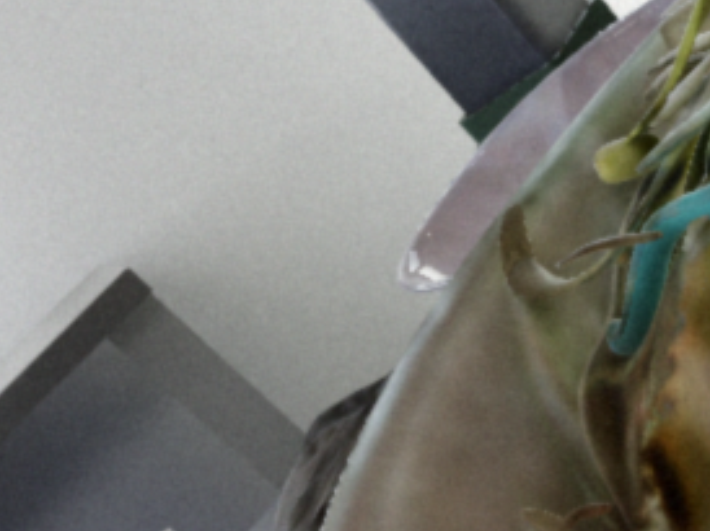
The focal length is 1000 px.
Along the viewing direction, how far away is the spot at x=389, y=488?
192mm
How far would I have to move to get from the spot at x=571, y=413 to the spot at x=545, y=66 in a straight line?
727mm
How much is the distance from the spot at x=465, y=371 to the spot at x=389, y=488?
42mm
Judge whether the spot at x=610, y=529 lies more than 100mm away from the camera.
yep
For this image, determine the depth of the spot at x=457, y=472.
201mm
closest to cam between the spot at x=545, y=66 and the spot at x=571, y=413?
the spot at x=571, y=413
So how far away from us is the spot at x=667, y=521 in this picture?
191mm
